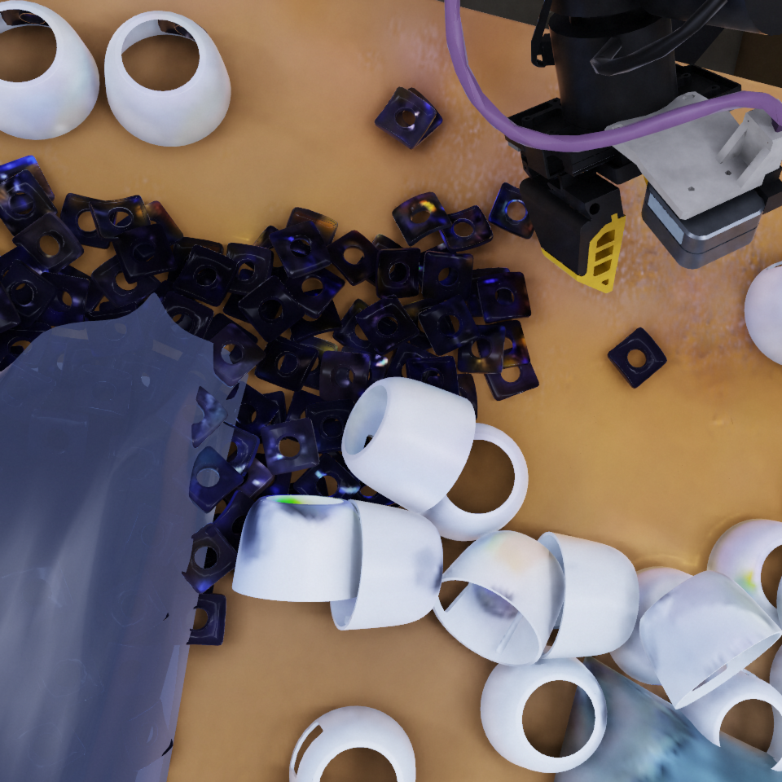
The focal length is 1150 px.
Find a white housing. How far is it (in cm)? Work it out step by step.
Position in the image: (152, 109)
Edges: (138, 14), (190, 143)
Span in pixels = sqrt((190 - 138)**2 + (143 - 14)**2) = 139 px
Real span ~ 7.3 cm
Distance from the camera = focal length * real span / span in pixels = 1150 * 7.3 / 139 = 60.4 cm
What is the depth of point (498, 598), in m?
0.647
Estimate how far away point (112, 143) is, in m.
0.638
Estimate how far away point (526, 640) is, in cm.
62.7
